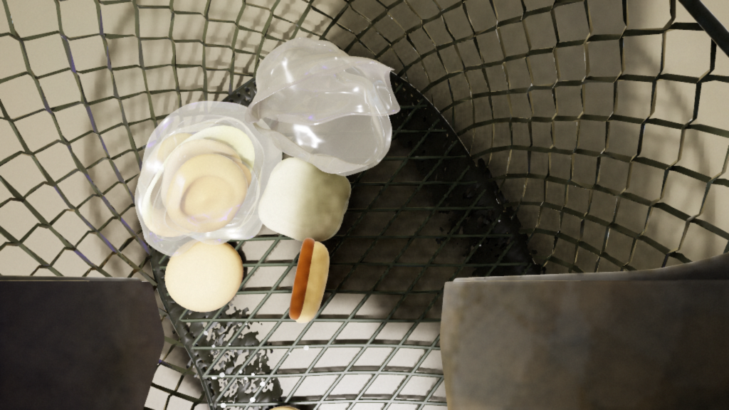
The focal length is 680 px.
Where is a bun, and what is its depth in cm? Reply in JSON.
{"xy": [191, 282], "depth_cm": 21.2}
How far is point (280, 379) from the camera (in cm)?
21.6
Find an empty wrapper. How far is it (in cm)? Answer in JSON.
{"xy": [347, 109], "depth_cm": 20.7}
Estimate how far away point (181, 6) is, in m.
0.237
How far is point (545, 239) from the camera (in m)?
0.217
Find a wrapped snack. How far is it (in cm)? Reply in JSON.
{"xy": [228, 164], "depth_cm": 19.7}
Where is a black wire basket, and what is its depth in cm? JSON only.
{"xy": [446, 156], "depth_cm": 21.8}
